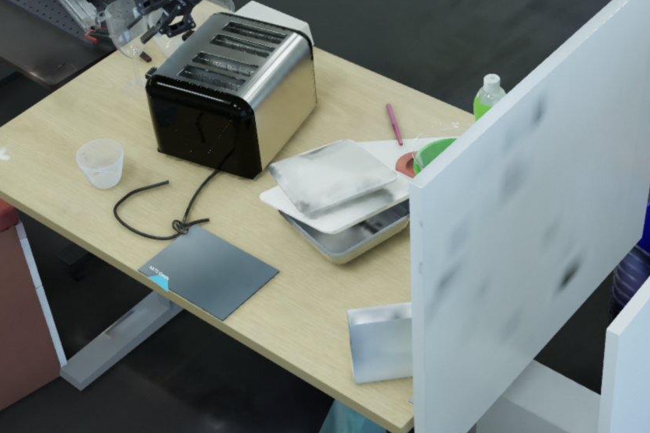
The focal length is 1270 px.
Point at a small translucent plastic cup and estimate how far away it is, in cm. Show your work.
Location: (103, 158)
Endpoints: (99, 139), (99, 188)
Size in the image = 188 - 139 = 49 px
Physical size: about 10.0 cm
Depth = focal length * physical size / size in the image = 1270 * 10.0 / 49 = 259.2 cm
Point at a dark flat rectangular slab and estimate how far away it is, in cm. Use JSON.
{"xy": [196, 274], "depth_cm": 232.0}
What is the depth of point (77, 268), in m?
3.330
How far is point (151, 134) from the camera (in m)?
2.632
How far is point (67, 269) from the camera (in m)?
3.328
